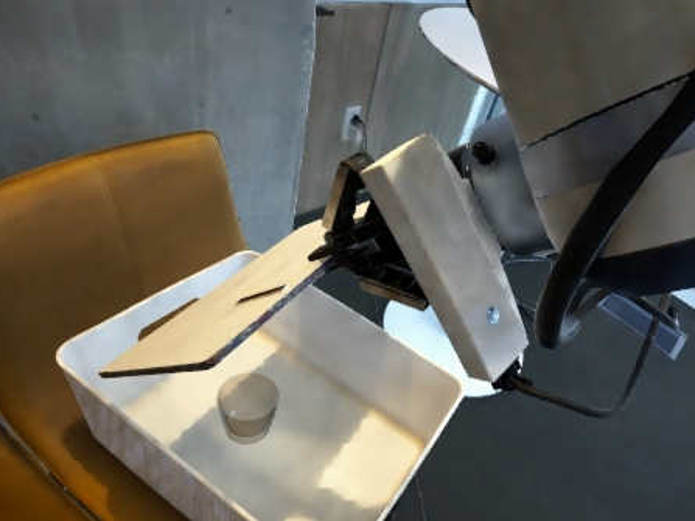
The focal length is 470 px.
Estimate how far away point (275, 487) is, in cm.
60.0
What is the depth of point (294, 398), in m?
0.704
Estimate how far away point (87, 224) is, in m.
0.562
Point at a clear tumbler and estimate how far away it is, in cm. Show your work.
Location: (251, 402)
Edge pixels: (247, 373), (247, 444)
Apparent span = 444 − 373 = 71 px
Actual span ≈ 9.3 cm
Distance = focal length × actual span ÷ apparent span = 470 × 9.3 ÷ 71 = 61.6 cm
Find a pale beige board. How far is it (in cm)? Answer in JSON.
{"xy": [190, 342], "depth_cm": 35.3}
